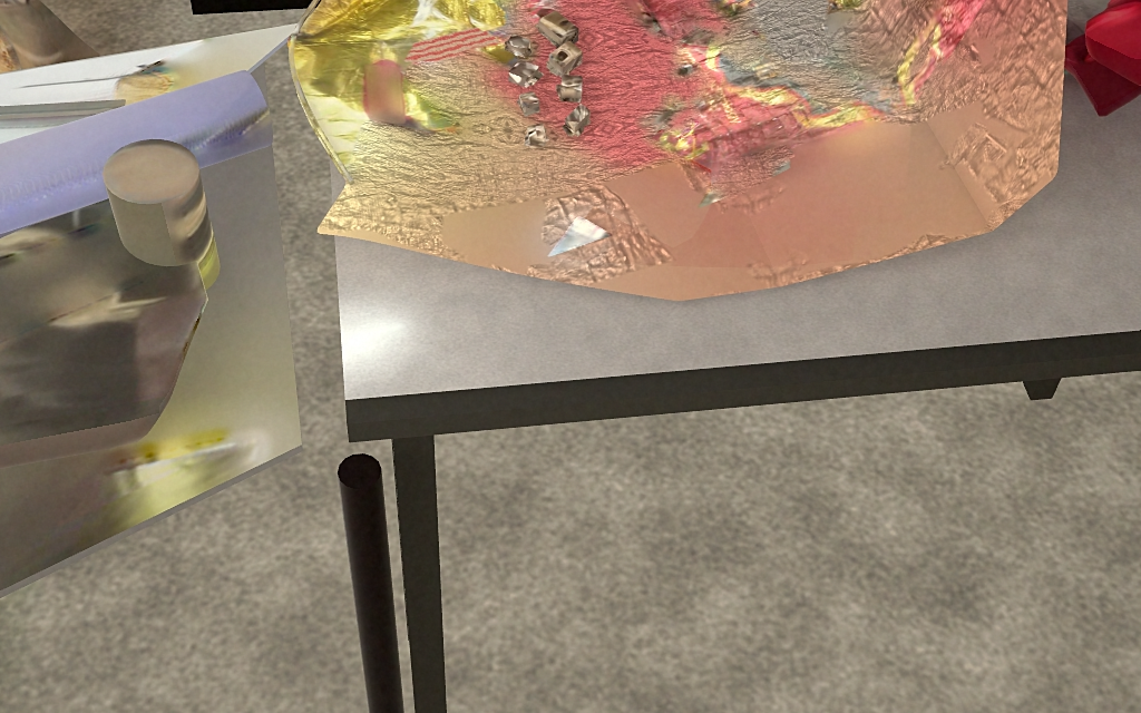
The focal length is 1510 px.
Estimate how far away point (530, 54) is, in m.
1.681
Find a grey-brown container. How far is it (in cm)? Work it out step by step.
Position in the image: (162, 228)
Opposite edges: (144, 140), (171, 265)
Size in the image = √((171 - 144)² + (265 - 140)²) = 128 px
Actual size ≈ 12.1 cm
Depth = focal length × actual size / size in the image = 1510 × 12.1 / 128 = 142.7 cm
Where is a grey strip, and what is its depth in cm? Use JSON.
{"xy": [69, 109], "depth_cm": 160.2}
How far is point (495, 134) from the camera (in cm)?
158.2
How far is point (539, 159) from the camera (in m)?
1.567
